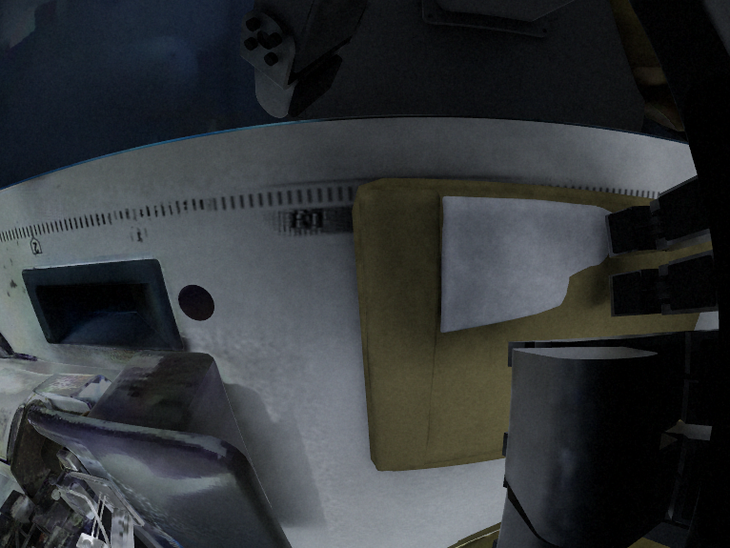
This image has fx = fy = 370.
Farther one, the spot at pixel <675, 207> or the spot at pixel <453, 47>? Answer: spot at pixel <453, 47>
Say the depth of the spot at pixel <510, 334>. (in m) Just the number. Answer: 0.20
I'm checking: the spot at pixel <685, 533> further than 0.06 metres from the camera? Return a boolean. Answer: true
How far is the spot at pixel <685, 533> located from the spot at pixel <510, 334> (m)? Just the number. Answer: 0.17
